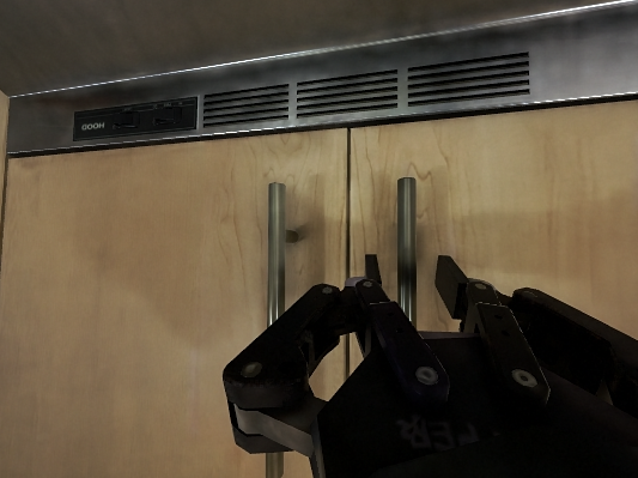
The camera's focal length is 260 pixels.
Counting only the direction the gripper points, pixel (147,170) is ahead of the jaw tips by 10 centimetres.
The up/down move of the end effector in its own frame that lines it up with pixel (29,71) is 14 centimetres up.
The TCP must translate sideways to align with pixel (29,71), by 35 centimetres to the left.
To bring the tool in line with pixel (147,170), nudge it left.
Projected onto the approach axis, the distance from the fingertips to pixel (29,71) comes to 13 centimetres.
